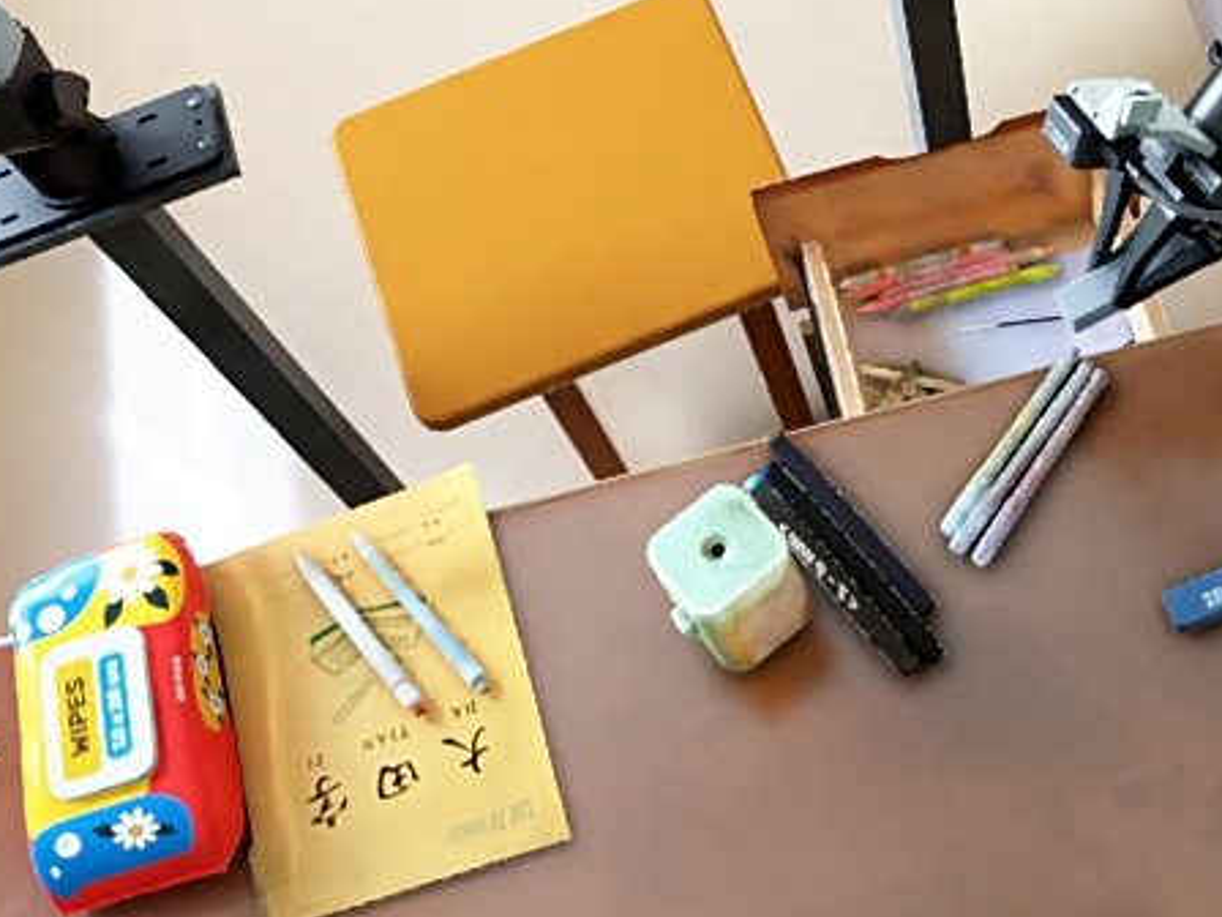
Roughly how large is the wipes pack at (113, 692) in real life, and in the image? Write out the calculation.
True size ≈ 21.0 cm
Opposite edges: (88, 554), (149, 892)
Apparent size = sqrt((149 - 88)^2 + (892 - 554)^2) = 343 px
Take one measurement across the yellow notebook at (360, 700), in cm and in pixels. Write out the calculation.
True size ≈ 18.4 cm
Opposite edges: (233, 734), (523, 657)
Apparent size = sqrt((523 - 233)^2 + (734 - 657)^2) = 300 px
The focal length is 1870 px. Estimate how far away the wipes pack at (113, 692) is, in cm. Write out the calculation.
Depth = focal length * true size / apparent size = 1870 * 21.0 / 343 = 114.5 cm
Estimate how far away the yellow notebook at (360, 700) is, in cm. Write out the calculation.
Depth = focal length * true size / apparent size = 1870 * 18.4 / 300 = 114.7 cm
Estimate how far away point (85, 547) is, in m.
2.093
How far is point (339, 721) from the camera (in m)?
1.127
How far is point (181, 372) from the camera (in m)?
2.175
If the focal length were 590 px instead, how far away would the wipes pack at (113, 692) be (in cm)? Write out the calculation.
Depth = focal length * true size / apparent size = 590 * 21.0 / 343 = 36.1 cm
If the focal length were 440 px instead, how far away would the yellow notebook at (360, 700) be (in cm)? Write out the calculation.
Depth = focal length * true size / apparent size = 440 * 18.4 / 300 = 27.0 cm
